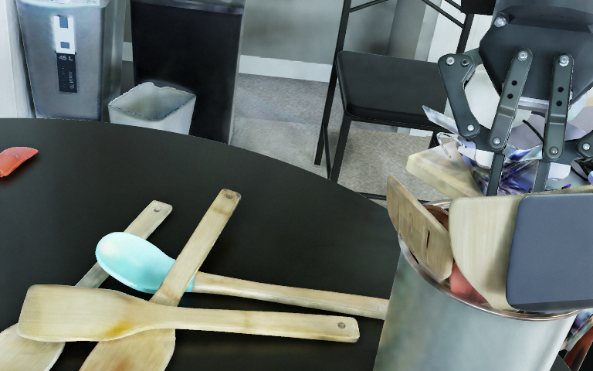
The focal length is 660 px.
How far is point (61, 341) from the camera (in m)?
0.548
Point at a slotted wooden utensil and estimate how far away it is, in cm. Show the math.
Position in the image: (400, 199)
Edges: (386, 181), (450, 273)
Span in pixels = sqrt((450 - 386)**2 + (273 - 181)**2) = 112 px
True span ~ 6.7 cm
Depth = focal length * true span / span in pixels = 660 * 6.7 / 112 = 39.5 cm
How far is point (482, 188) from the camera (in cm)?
93.3
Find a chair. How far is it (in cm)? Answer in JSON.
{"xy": [357, 73], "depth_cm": 204.8}
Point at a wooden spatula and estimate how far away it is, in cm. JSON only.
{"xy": [225, 209], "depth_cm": 71.3}
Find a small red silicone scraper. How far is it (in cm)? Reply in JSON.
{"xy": [8, 156], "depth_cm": 78.7}
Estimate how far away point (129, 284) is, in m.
0.611
